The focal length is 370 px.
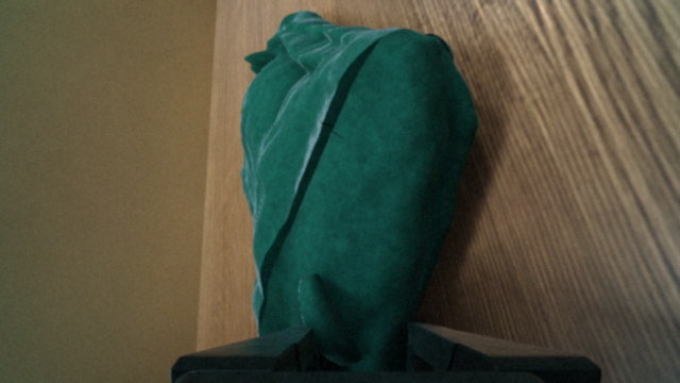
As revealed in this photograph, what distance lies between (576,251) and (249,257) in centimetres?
30.2

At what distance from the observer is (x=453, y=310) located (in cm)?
15.1

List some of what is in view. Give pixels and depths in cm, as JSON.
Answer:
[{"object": "green cloth", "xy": [366, 125], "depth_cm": 12.3}]

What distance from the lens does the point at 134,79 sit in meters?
0.587

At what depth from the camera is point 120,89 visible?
567 mm

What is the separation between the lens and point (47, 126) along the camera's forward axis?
1.612ft

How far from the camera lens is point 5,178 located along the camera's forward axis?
0.444 meters

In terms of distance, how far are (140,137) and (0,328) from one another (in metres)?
0.285

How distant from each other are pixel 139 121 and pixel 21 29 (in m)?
0.196

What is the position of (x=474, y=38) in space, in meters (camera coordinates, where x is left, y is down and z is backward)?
(-0.060, -0.068, -0.164)

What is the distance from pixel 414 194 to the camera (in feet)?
0.405

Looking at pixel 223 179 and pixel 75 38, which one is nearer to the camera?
pixel 223 179

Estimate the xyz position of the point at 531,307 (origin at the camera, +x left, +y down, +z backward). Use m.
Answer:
(-0.065, 0.039, -0.125)

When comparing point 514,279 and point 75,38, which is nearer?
point 514,279

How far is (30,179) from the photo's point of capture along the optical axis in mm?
457

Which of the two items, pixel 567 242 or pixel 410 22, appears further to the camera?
pixel 410 22

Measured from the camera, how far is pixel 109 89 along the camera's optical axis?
1.831 ft

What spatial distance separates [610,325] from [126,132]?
603 mm
